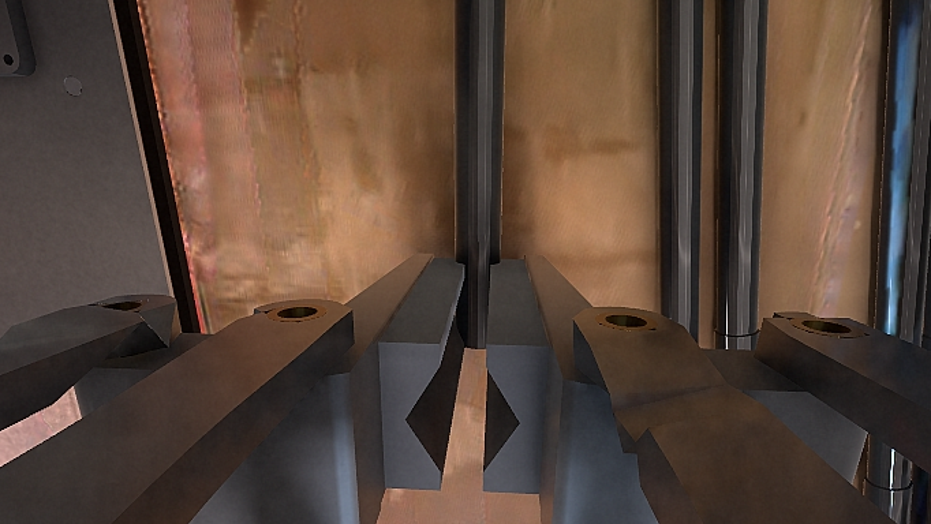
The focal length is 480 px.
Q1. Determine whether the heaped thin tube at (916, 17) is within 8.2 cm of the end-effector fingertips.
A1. no

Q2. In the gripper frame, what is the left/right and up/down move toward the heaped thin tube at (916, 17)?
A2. 8.7 cm to the right / 5.9 cm up

